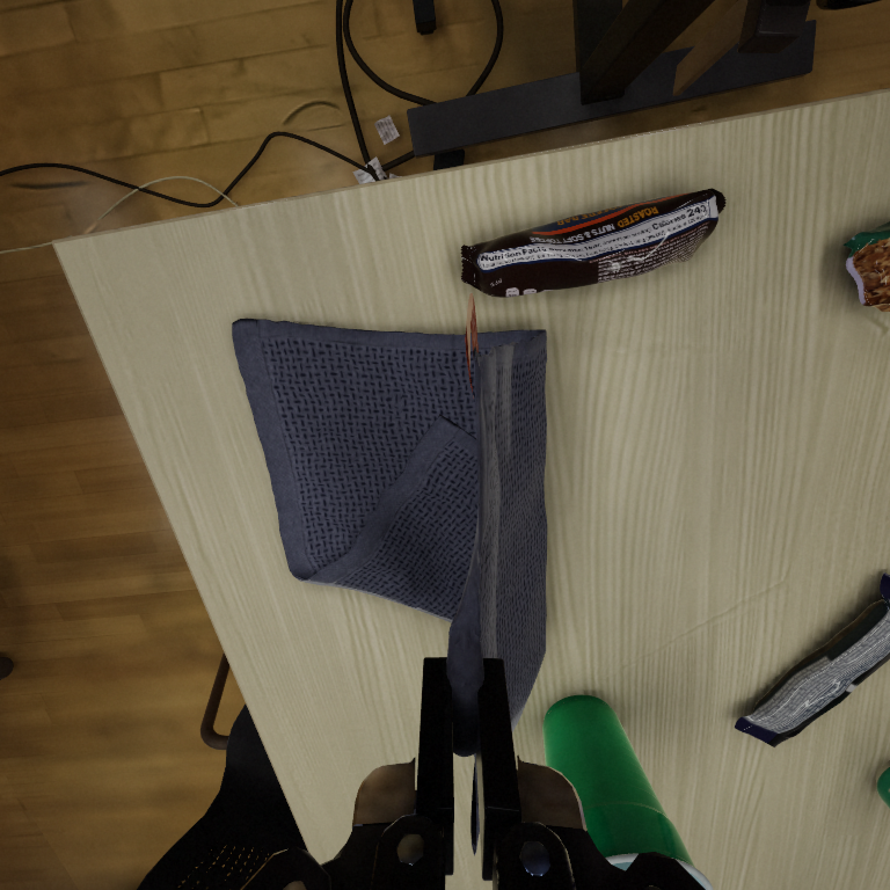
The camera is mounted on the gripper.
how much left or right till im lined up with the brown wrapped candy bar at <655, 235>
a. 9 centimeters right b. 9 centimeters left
a.
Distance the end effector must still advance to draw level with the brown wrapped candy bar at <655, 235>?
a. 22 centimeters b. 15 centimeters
b.
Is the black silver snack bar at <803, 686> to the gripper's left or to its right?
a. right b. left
a.
